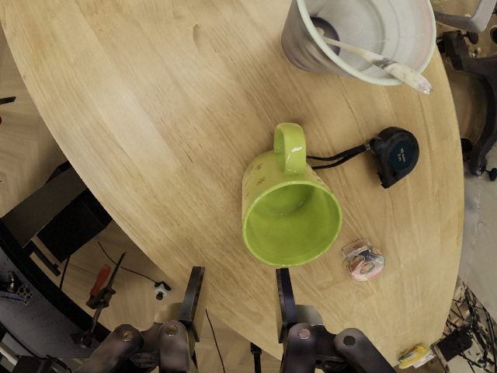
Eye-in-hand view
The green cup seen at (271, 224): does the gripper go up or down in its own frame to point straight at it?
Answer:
down
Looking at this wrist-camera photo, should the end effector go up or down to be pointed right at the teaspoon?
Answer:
up
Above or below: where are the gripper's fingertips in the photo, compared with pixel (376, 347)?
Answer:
above
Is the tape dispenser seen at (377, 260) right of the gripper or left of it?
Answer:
right
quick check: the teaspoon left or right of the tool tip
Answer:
right
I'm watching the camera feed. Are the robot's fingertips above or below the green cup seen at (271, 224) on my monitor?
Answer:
below
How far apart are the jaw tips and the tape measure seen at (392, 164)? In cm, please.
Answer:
21.4 cm
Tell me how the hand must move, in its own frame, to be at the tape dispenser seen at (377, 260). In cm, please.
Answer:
20.5 cm right / 13.2 cm down / 14.2 cm forward
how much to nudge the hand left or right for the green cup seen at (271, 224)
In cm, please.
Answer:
3.1 cm right
